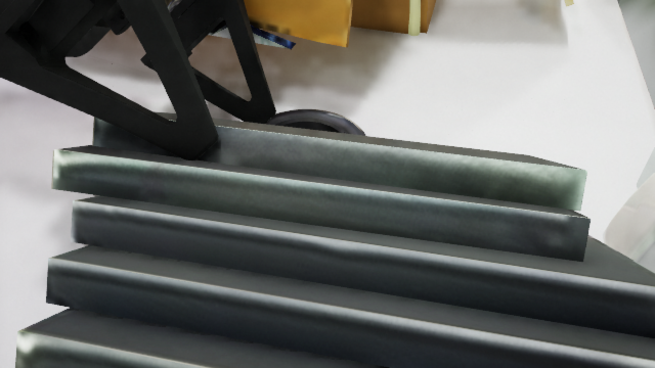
Checking: how far is the leaning black box located at (155, 300) from point (130, 64)?
264 millimeters
Please give distance of point (325, 339) from point (62, 2).
140 millimeters
what is distance of the leaning black box located at (155, 300) to the camera
151 millimeters
what is the distance from camera to point (130, 64) minus the distance to point (336, 299)
222 millimeters
